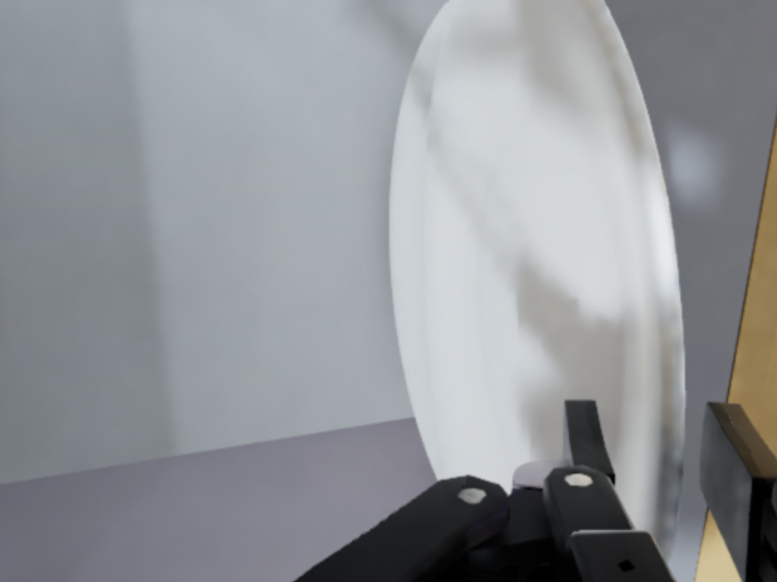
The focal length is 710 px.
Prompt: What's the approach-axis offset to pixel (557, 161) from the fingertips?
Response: 9.2 centimeters

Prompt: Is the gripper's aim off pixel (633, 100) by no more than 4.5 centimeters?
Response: no

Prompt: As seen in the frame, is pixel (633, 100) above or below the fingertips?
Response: above

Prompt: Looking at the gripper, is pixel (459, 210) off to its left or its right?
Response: left

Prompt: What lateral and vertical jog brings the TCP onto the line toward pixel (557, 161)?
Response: 1.7 centimeters to the left / 5.9 centimeters up

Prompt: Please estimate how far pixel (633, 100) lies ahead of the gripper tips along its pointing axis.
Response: 0.6 centimeters

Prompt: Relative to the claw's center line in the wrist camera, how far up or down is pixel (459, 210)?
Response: 2.9 centimeters up

